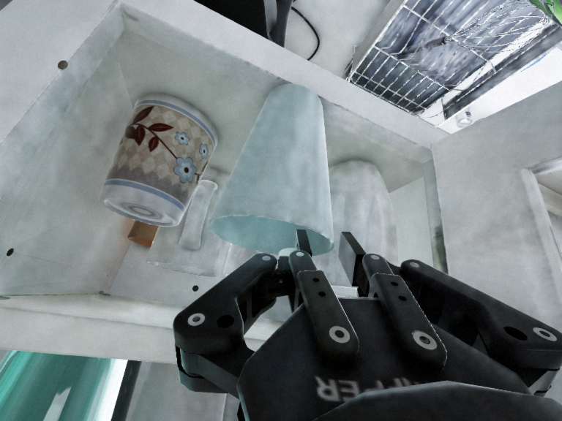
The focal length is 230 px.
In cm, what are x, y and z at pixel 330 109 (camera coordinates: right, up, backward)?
(4.6, 9.4, -20.9)

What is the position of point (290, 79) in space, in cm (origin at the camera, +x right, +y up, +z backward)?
(0.8, 11.2, -19.2)

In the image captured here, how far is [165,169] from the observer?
0.204m

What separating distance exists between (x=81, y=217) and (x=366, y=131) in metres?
0.288

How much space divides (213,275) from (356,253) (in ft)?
0.822

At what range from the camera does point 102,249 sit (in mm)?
278

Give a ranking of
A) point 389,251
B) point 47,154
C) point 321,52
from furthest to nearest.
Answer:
point 321,52 > point 389,251 > point 47,154

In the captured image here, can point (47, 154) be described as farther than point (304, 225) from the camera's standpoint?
Yes

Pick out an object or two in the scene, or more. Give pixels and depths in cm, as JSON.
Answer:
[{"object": "light blue cup", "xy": [285, 197], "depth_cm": 12.8}, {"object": "metal whisk", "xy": [426, 46], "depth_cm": 51.7}, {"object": "printed mug", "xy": [151, 146], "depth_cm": 20.2}]

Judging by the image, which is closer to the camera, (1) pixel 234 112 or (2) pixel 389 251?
(2) pixel 389 251

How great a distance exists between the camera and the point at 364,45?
54.1cm

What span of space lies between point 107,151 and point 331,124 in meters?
0.224

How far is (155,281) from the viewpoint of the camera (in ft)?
1.235

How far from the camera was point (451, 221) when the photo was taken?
0.609ft

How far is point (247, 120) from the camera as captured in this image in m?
0.237

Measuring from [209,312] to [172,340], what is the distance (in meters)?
0.080

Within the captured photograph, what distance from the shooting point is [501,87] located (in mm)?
740

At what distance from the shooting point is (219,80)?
0.199 metres
